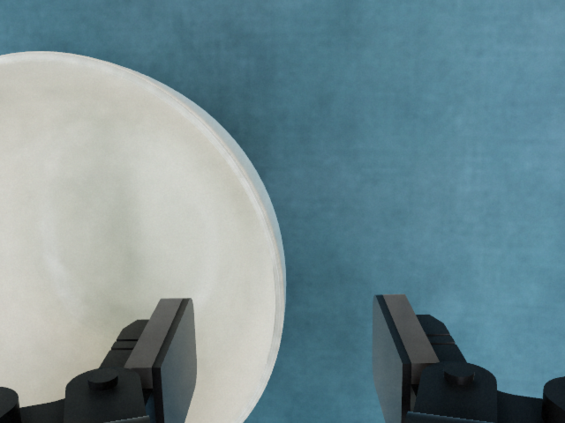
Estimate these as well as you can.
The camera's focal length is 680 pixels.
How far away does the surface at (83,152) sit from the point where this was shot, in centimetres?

Roughly 22.0cm

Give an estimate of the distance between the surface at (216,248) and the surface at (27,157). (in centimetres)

Roughly 6.7cm

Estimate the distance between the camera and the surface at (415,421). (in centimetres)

Roughly 8.9cm

